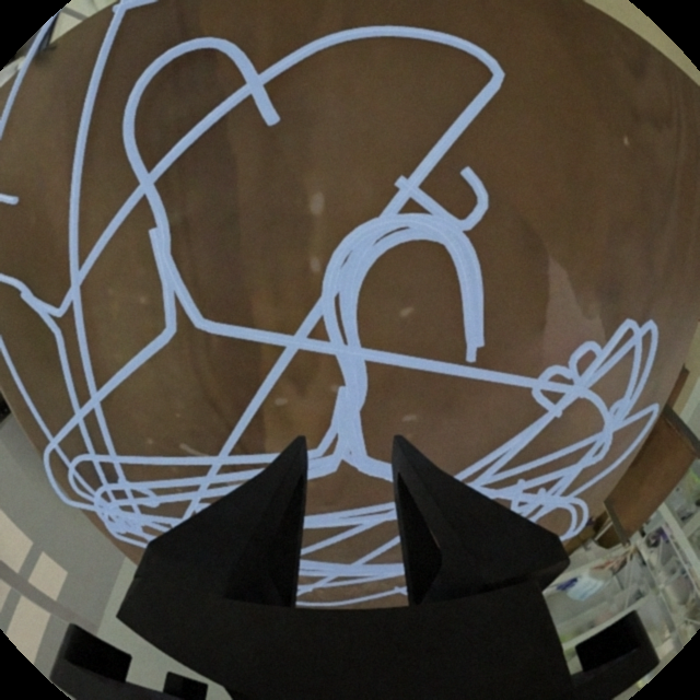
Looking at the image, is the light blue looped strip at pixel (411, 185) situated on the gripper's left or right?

right

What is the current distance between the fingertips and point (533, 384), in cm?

8.5 cm

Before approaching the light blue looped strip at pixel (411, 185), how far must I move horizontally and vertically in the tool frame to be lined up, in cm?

2.3 cm to the right, 9.5 cm up

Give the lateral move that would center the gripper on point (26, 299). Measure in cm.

19.3 cm to the left

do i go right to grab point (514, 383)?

yep

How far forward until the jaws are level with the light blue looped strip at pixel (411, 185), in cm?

2.3 cm

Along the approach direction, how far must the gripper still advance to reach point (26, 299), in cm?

2.6 cm

